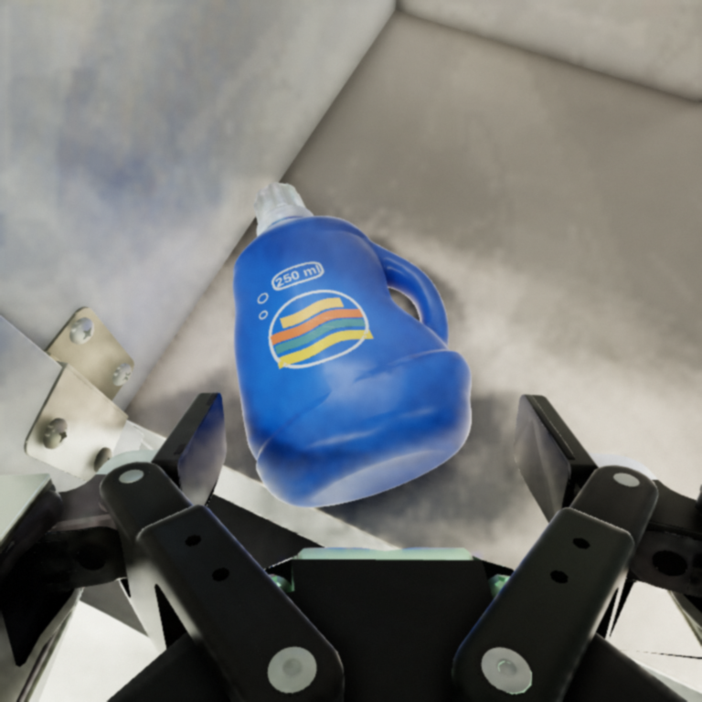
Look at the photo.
| viewer distance to the blue toy seen at 323,288 | 160 millimetres. |
| camera depth of pixel 173,275 | 181 millimetres. |
| pixel 675,600 vs pixel 332,696 closest | Pixel 332,696. |
